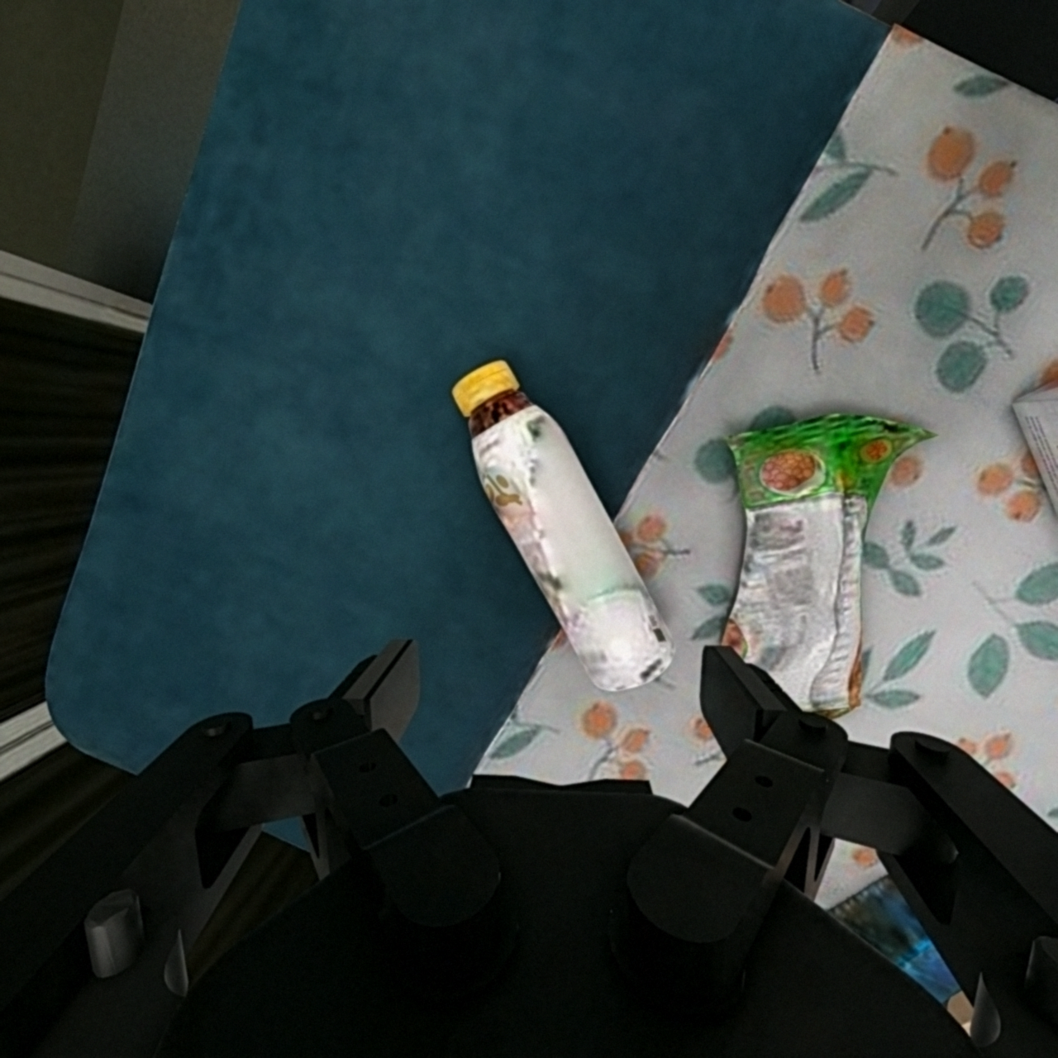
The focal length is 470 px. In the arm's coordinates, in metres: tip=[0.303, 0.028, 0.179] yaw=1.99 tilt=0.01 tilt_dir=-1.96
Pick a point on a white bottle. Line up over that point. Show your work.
White bottle: at (630, 632)
Spot straight below the gripper: (558, 562)
Error right in the image ≈ 0.044 m
Error up in the image ≈ -0.043 m
Image right, in the arm's axes = (cos(yaw), sin(yaw)) = (cos(1.99), sin(1.99)) = (-0.407, 0.913)
Image up, in the arm's axes = (-sin(yaw), cos(yaw)) = (-0.913, -0.407)
Move = error right · image right + error up · image up = 0.044 · (-0.407, 0.913) + (-0.043) · (-0.913, -0.407) = (0.021, 0.058) m
Goal = tip + move = (0.303, 0.028) + (0.021, 0.058) = (0.324, 0.086) m
Distance to move = √(0.021² + 0.058²) = 0.062 m
Already lined up (within 0.02 m)? 0.062 ≥ 0.02, so no
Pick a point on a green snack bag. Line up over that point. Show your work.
Green snack bag: at (793, 537)
Spot straight below the gripper: (558, 562)
Error right in the image ≈ 0.152 m
Error up in the image ≈ 0.010 m
Image right, in the arm's axes = (cos(yaw), sin(yaw)) = (cos(1.99), sin(1.99)) = (-0.407, 0.913)
Image up, in the arm's axes = (-sin(yaw), cos(yaw)) = (-0.913, -0.407)
Move = error right · image right + error up · image up = 0.152 · (-0.407, 0.913) + 0.010 · (-0.913, -0.407) = (-0.071, 0.135) m
Goal = tip + move = (0.303, 0.028) + (-0.071, 0.135) = (0.232, 0.163) m
Distance to move = √((-0.071)² + 0.135²) = 0.153 m
Already lined up (within 0.02 m)? 0.153 ≥ 0.02, so no
